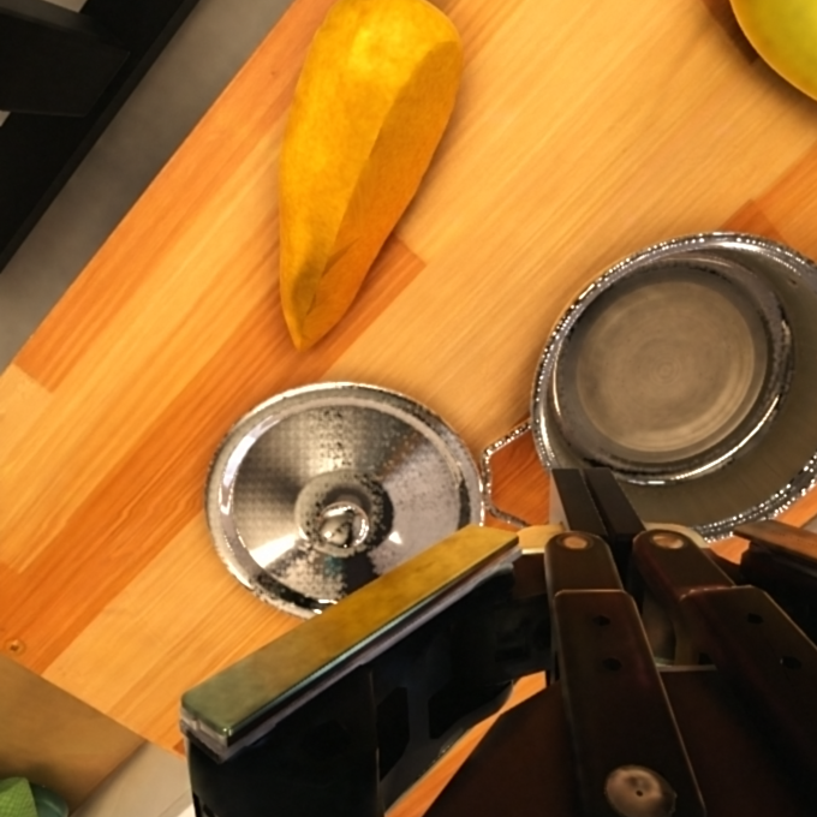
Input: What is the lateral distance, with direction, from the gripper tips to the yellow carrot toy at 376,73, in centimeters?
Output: 4.9 centimeters left
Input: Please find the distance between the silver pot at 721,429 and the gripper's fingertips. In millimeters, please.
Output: 91 millimeters
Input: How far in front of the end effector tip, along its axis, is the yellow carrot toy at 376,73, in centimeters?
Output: 1.4 centimeters
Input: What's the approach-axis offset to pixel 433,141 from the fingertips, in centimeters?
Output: 3.9 centimeters
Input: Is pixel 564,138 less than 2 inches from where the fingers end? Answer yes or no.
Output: no
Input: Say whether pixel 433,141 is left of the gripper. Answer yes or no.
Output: yes
